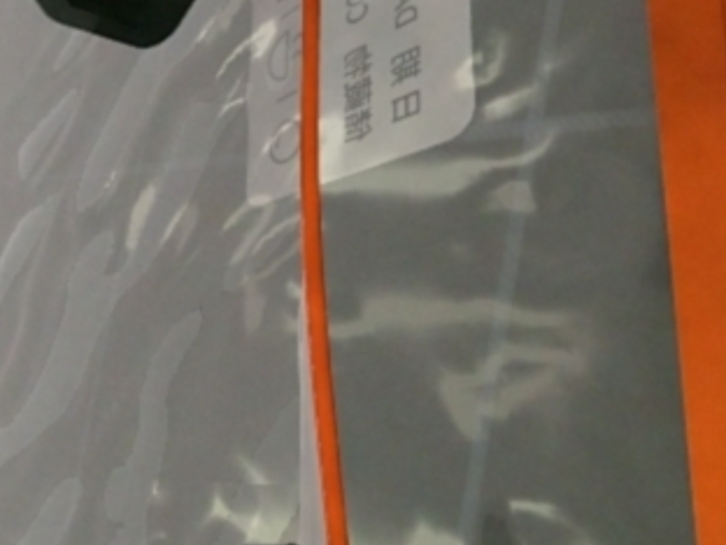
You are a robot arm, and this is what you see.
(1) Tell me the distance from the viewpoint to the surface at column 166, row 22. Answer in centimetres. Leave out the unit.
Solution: 7.4
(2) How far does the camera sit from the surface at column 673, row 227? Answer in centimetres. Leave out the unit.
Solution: 9.1
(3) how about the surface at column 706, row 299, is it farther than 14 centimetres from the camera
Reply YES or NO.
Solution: NO.
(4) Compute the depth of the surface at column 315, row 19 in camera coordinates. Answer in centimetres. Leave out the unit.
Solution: 5.5
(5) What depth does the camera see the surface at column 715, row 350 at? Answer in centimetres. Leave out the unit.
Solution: 8.4
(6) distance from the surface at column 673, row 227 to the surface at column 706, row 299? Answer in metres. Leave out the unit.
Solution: 0.010
